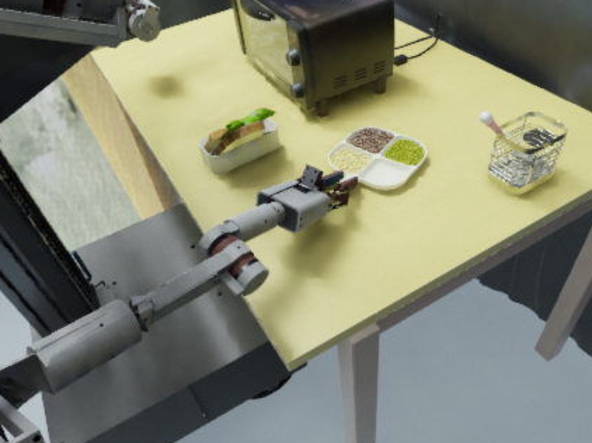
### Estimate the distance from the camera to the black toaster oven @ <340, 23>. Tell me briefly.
96.2 centimeters, roughly.

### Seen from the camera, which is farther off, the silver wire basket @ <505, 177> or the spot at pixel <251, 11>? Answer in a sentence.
The spot at pixel <251, 11> is farther.

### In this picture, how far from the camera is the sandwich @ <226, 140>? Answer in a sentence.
I'd say 88.0 centimeters.

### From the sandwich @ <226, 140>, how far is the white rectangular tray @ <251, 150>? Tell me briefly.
10.0 centimeters or so.

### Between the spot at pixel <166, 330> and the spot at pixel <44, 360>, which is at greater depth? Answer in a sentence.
The spot at pixel <166, 330>, it's more distant.

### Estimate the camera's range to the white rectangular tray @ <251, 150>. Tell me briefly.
Roughly 97.2 centimeters.

